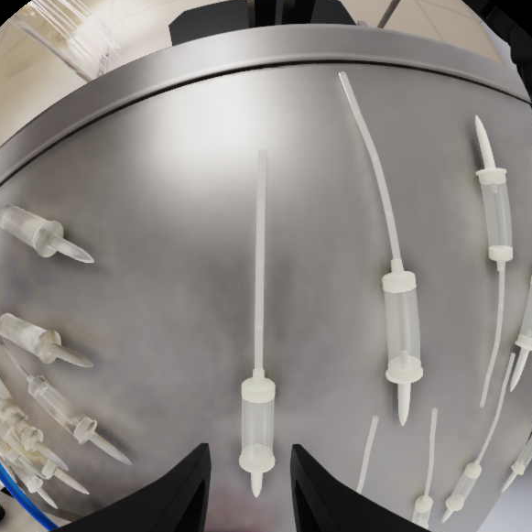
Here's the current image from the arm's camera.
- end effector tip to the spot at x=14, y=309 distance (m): 0.155
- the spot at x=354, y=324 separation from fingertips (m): 0.070
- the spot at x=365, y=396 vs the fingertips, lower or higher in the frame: higher
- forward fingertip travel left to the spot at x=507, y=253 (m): 0.008
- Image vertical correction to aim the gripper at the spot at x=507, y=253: up
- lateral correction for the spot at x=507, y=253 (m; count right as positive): +0.125
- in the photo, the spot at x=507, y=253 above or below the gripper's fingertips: above
